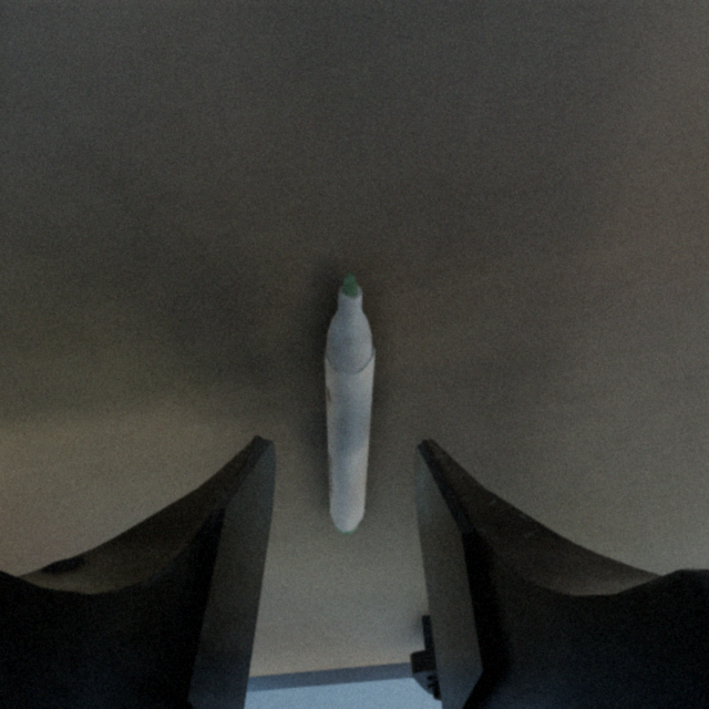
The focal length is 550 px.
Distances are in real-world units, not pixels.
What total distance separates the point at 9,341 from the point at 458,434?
0.414 ft

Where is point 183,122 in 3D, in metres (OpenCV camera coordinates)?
(-0.030, -0.040, 0.095)

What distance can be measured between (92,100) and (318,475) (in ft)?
0.433

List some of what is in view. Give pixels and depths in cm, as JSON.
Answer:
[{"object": "white marker", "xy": [349, 486], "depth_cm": 17.0}]

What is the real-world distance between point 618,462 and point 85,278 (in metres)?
0.171

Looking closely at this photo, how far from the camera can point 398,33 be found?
85 millimetres

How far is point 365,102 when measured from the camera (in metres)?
0.093

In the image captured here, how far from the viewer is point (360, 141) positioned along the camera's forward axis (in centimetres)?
9.8

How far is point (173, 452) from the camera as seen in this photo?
0.175 m

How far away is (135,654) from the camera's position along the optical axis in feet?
0.205

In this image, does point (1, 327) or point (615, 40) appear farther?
point (1, 327)

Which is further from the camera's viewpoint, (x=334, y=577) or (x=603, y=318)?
(x=334, y=577)

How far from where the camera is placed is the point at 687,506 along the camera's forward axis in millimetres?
213

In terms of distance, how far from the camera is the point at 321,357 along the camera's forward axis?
14.2 centimetres

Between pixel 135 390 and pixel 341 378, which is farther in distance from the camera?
pixel 135 390

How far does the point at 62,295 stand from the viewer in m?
0.124

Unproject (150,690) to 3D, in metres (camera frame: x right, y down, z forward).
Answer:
(-0.025, 0.042, 0.067)

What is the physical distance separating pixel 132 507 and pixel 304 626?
16.5 centimetres
